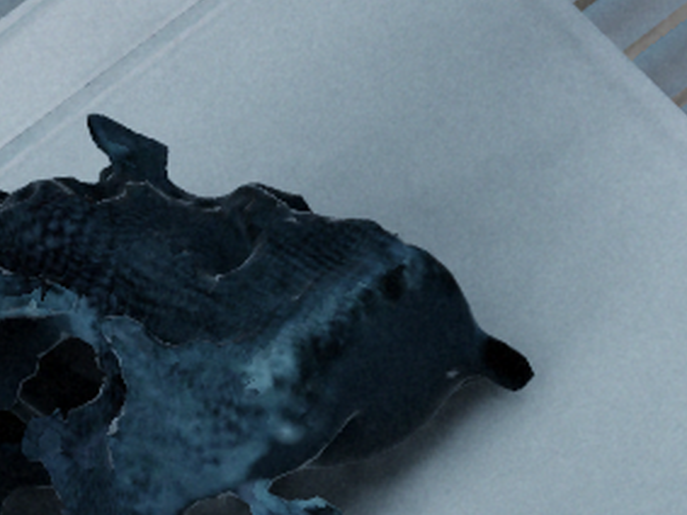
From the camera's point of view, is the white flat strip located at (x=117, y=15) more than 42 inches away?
Yes.

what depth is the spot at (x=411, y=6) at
48.8 inches.

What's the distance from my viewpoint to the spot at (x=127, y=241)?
41.6 inches.

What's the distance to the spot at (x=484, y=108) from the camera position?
46.2 inches.

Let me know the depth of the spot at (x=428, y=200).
45.5 inches.

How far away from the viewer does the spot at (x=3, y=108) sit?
52.4 inches.

